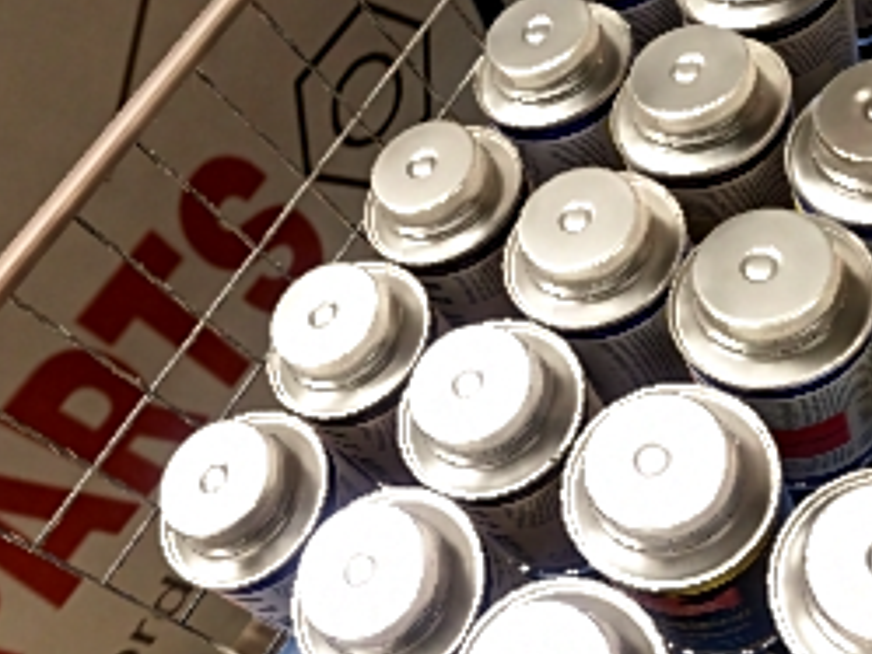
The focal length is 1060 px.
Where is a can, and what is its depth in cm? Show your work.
Location: (414, 585)
Opposite edges: (308, 548), (469, 634)
Apparent span = √((469 − 308)² + (634 − 548)²) = 183 px
Physical span ≈ 5.7 cm
Distance = focal length × physical span ÷ apparent span = 1060 × 5.7 ÷ 183 = 33.0 cm
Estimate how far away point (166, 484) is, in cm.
36.5
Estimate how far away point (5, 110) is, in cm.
78.7
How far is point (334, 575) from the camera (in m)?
0.323
